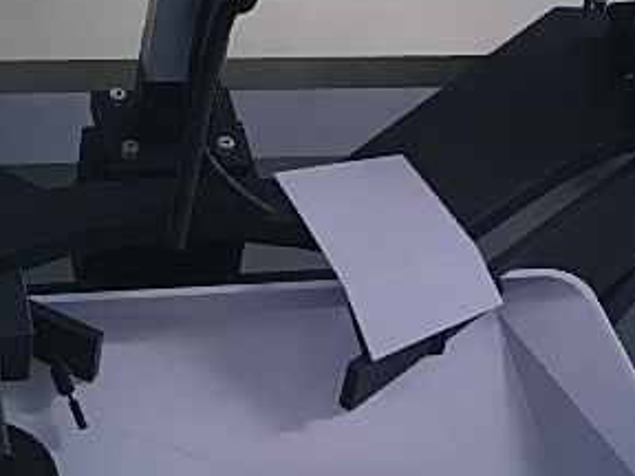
1. Give an estimate of the distance between the surface at column 364, row 406 and the surface at column 155, row 131. Tell me briefly.
I'd say 0.18 meters.
2. How far is the surface at column 380, row 342 to the surface at column 384, row 232? Tell me briefly.
Around 0.07 meters.
3. Estimate the camera's range to the surface at column 483, row 184. Tell me briefly.
About 1.43 meters from the camera.
4. Quick one: depth of the surface at column 175, row 362? Tell me briefly.
Looks like 1.37 meters.
